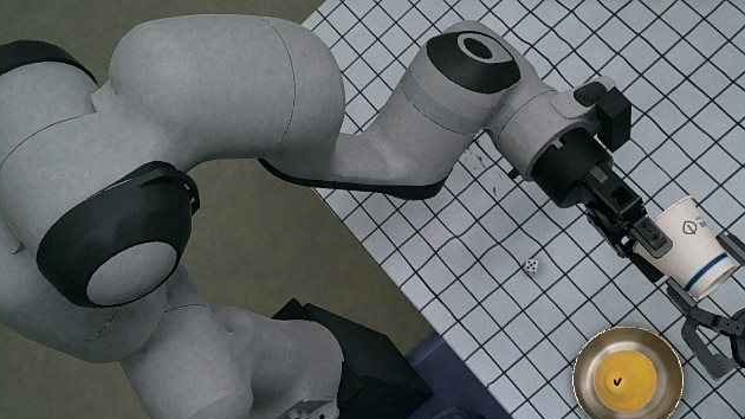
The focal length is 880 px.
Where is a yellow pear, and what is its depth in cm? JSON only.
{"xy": [627, 384], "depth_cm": 103.8}
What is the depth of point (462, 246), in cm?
121.7
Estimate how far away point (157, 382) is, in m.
0.88
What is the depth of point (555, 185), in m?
0.89
